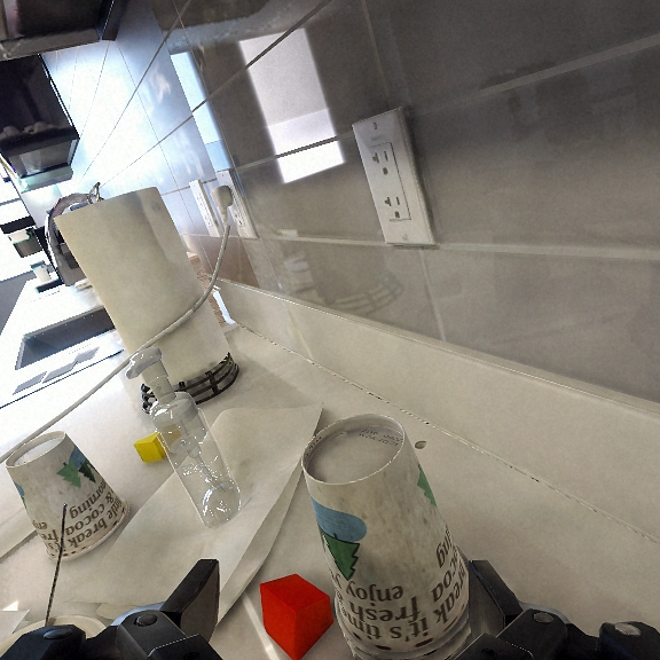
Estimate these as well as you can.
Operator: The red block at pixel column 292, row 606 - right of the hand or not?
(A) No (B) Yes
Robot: A
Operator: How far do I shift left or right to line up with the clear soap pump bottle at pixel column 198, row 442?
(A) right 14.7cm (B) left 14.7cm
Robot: B
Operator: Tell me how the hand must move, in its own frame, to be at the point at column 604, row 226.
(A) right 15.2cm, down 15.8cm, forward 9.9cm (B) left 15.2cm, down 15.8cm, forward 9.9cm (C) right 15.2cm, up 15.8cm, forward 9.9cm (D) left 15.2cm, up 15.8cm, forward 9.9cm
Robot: C
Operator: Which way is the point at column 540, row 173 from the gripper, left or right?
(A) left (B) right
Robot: B
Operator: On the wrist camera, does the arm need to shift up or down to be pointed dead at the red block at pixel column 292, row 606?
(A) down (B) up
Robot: A
